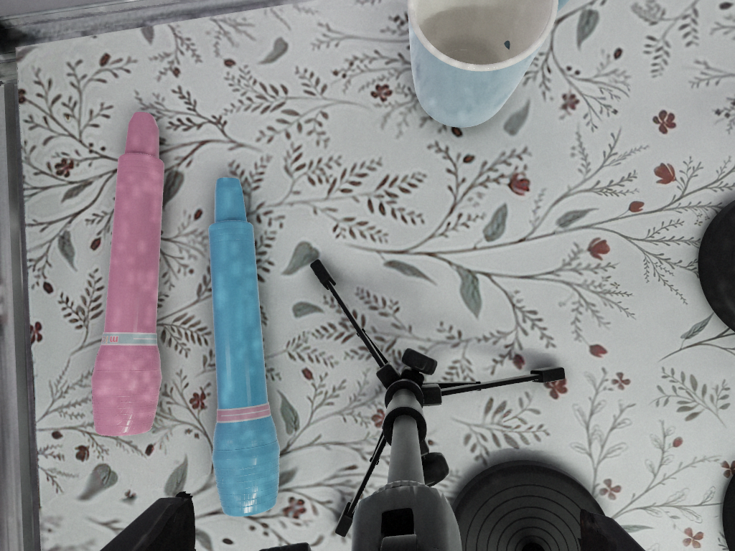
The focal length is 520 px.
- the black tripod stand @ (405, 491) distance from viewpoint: 10.2 centimeters
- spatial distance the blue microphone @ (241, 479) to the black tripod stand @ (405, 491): 27.0 centimeters
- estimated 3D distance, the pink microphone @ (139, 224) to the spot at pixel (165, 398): 13.2 centimeters
